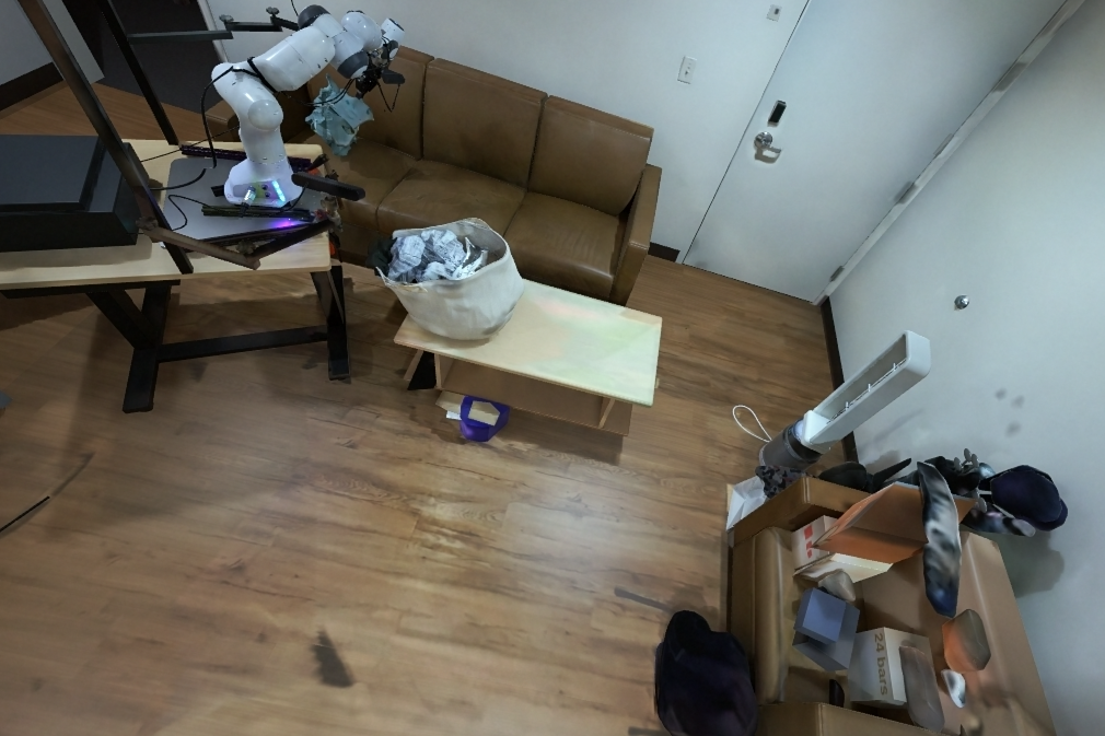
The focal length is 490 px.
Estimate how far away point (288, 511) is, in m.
1.852
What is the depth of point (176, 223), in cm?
156.5
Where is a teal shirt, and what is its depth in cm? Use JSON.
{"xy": [335, 127], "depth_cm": 216.9}
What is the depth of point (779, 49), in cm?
222.7
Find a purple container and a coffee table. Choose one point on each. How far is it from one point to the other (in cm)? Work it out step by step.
Purple container: pixel (486, 424), depth ≈ 209.6 cm
Coffee table: pixel (600, 369), depth ≈ 204.7 cm
Difference across the image ≈ 54.6 cm
Depth difference = 209.6 - 204.7 = 4.9 cm
Distance = √(difference across the image² + depth difference²) = √(54.6² + 4.9²) = 54.8 cm
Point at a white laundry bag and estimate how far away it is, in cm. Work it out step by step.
Position in the image: (487, 290)
Edges: (394, 291), (517, 271)
Size in pixels = √((517 - 394)² + (291 - 271)²) = 125 px
Physical size ≈ 44.0 cm
Distance from the camera = focal length × physical size / size in pixels = 490 × 44.0 / 125 = 172.5 cm
